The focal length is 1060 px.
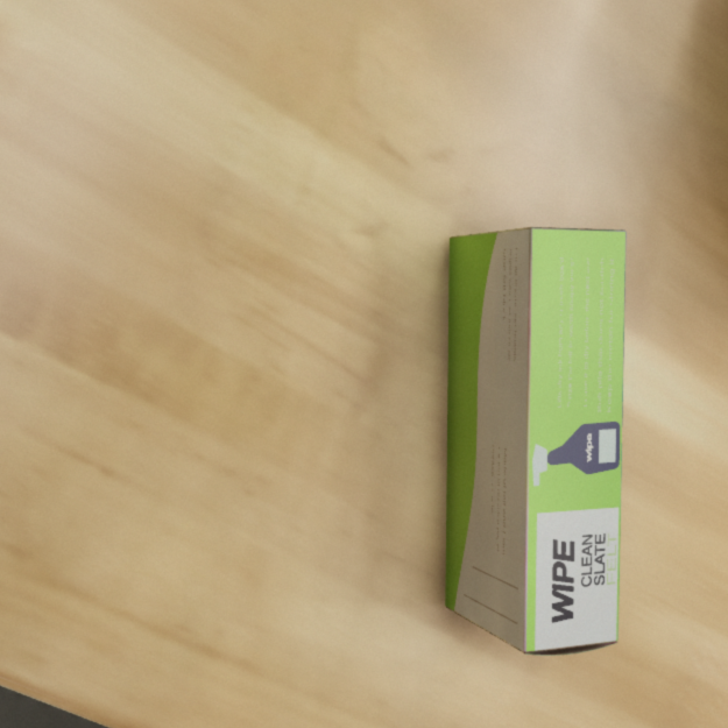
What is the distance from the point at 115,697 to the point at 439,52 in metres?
0.238

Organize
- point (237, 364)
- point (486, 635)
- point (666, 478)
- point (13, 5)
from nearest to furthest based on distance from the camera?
point (13, 5), point (237, 364), point (486, 635), point (666, 478)

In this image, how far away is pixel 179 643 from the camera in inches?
13.41

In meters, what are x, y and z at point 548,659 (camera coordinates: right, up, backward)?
(0.067, -0.109, -0.395)

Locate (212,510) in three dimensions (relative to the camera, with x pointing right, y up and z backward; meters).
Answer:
(-0.049, -0.047, -0.342)

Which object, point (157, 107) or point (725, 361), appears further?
point (725, 361)

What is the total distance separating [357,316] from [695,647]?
0.192 meters

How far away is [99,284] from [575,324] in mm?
147

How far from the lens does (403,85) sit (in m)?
0.360

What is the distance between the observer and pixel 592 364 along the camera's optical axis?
33.2 centimetres

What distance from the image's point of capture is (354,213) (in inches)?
14.01

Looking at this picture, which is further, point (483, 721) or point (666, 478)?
point (666, 478)

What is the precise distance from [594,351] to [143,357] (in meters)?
0.140

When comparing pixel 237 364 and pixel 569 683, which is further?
pixel 569 683

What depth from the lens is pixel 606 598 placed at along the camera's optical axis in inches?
13.32

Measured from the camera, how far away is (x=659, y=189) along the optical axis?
40.3cm

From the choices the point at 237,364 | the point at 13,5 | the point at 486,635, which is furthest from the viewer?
the point at 486,635

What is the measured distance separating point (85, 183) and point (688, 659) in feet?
0.946

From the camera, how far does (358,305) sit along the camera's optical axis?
358mm

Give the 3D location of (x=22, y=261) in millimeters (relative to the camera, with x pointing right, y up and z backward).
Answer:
(-103, 31, -315)

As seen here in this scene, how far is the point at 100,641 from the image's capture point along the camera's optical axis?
0.330m

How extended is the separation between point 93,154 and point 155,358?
0.066 metres

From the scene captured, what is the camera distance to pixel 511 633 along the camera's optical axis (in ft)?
1.097
